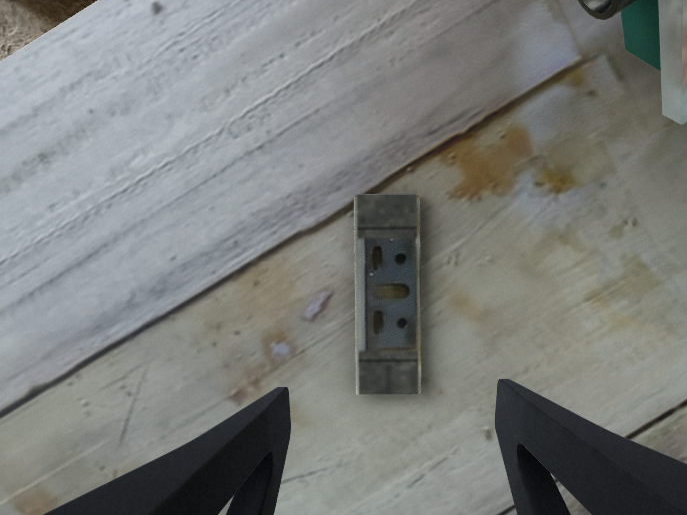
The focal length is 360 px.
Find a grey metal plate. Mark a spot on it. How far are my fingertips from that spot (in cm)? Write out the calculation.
Where the fingertips would meet: at (392, 404), depth ≈ 9.2 cm
Grey metal plate: at (380, 262), depth ≈ 14.5 cm
Forward = object depth − fingertip depth = 14.5 − 9.2 = 5.3 cm
Right of the fingertips ≈ -0.4 cm
Down from the fingertips ≈ -3.2 cm
Straight-line distance = √(forward² + right² + down²) = √(5.3² + (-0.4)² + (-3.2)²) = 6.2 cm
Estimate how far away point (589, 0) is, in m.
0.08
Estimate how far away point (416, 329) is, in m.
0.14
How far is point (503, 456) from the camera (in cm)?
8.5
